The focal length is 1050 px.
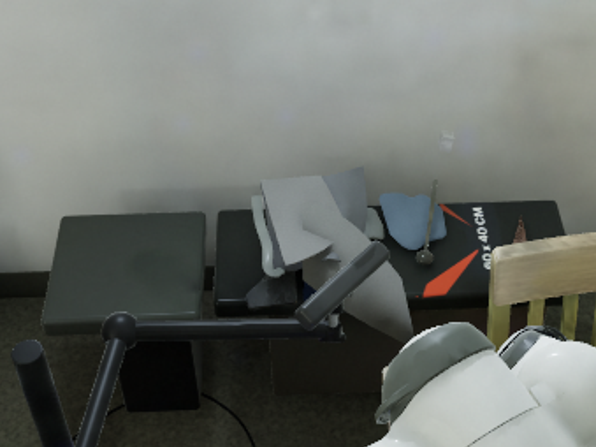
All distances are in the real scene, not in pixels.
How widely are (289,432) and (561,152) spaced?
938mm

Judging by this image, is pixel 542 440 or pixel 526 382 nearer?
pixel 542 440

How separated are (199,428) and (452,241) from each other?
76.1cm

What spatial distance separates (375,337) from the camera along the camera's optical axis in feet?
7.97

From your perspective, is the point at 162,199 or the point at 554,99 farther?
the point at 162,199

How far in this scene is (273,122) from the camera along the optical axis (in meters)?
2.43

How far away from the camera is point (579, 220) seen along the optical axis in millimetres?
2684

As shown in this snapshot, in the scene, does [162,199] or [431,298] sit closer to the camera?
[431,298]

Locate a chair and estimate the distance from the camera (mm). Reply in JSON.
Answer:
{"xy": [538, 266], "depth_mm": 1722}

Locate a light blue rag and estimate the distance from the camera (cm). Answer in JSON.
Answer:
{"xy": [408, 224], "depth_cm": 233.5}

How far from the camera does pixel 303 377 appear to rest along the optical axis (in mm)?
2534

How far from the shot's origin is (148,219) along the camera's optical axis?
240.2cm

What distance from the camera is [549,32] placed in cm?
225.9

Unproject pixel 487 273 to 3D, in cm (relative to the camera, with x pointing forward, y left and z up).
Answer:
(226.2, -41.1, -10.8)

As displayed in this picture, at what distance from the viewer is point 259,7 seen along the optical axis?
7.223ft

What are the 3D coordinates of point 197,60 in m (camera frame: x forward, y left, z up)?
(2.297, 0.218, 0.355)

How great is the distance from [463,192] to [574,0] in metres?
0.59

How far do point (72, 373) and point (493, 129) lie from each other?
119.9 centimetres

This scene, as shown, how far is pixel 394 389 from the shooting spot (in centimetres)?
90.4
